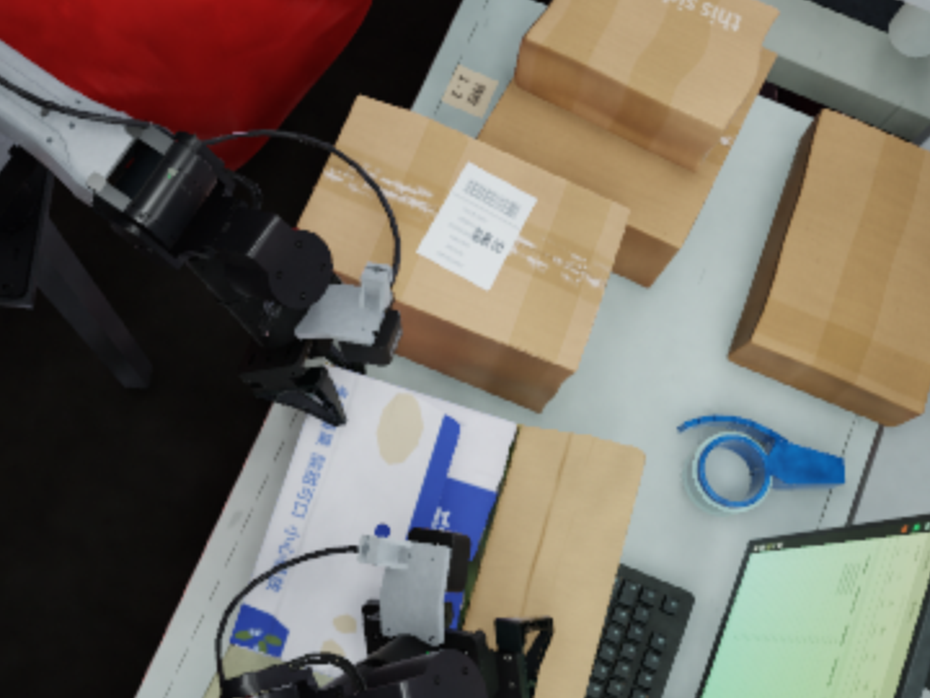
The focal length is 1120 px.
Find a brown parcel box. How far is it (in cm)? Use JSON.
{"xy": [889, 239], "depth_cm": 116.7}
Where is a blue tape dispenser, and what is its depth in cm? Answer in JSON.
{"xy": [809, 469], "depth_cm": 113.7}
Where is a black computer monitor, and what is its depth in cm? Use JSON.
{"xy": [791, 637], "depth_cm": 90.7}
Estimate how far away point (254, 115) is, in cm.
168.8
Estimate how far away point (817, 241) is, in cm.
116.1
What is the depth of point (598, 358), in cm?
119.5
